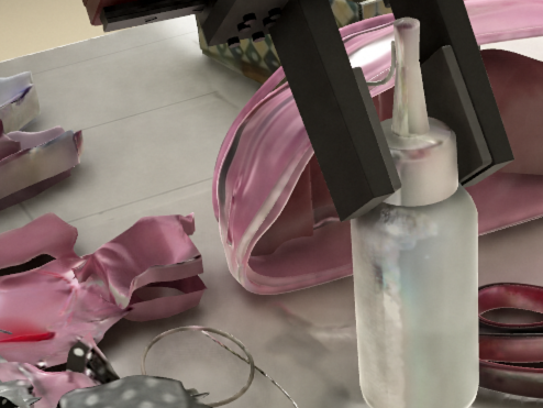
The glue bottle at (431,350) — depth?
39 centimetres
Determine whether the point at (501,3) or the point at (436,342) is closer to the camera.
The point at (436,342)
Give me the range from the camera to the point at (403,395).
39 centimetres
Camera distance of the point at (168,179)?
59 centimetres
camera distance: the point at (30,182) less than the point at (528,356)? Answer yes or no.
No
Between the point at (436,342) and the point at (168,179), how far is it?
24 centimetres
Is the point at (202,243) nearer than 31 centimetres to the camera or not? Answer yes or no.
No
